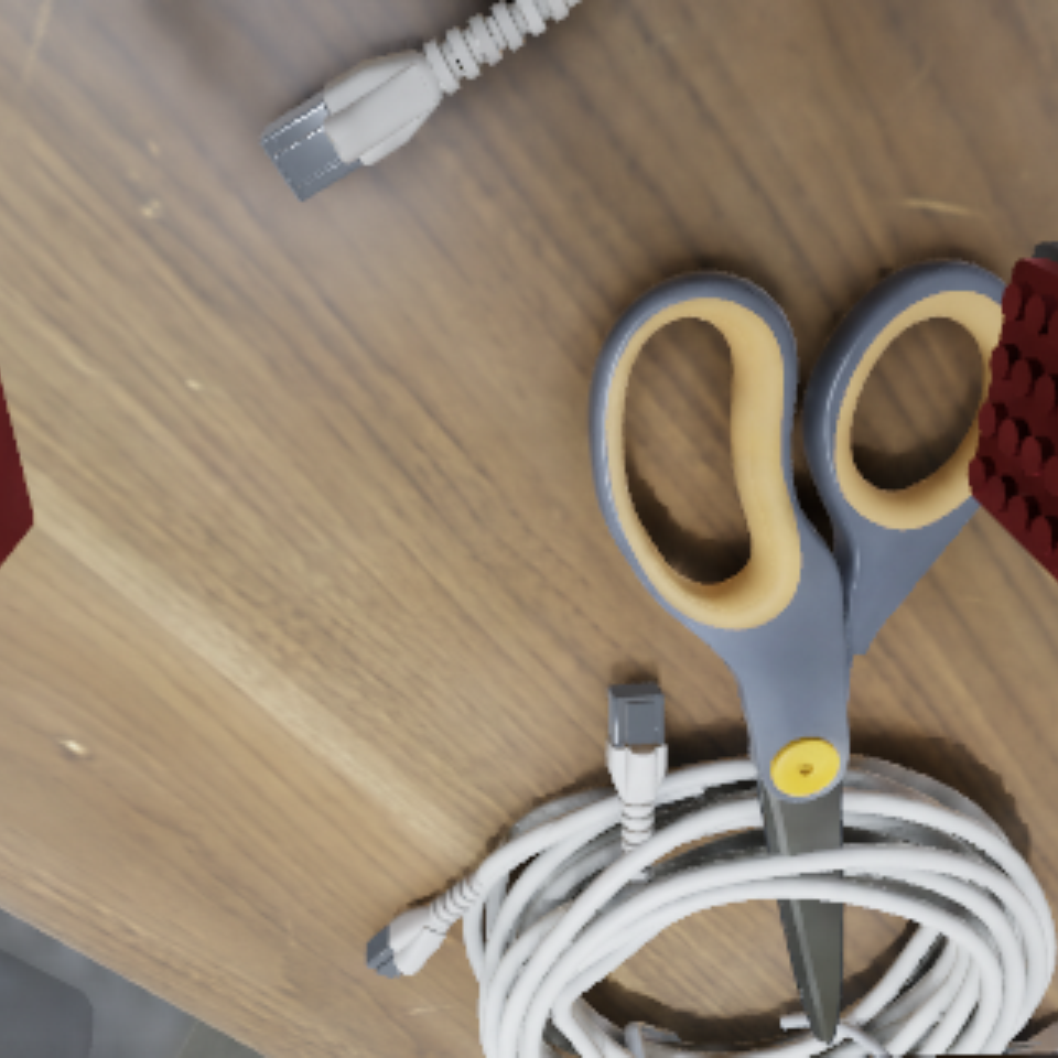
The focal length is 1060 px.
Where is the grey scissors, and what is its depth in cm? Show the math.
Location: (811, 646)
Opposite edges: (605, 522), (928, 566)
Size in pixels = √((928 - 605)² + (566 - 522)²) = 326 px
Real size ≈ 6.7 cm
Depth = focal length · real size / size in pixels = 1060 · 6.7 / 326 = 21.8 cm
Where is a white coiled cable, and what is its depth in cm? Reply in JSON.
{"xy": [623, 904], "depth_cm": 24.9}
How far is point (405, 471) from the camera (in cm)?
21.6
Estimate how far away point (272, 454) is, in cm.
21.1
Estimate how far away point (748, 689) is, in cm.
21.7
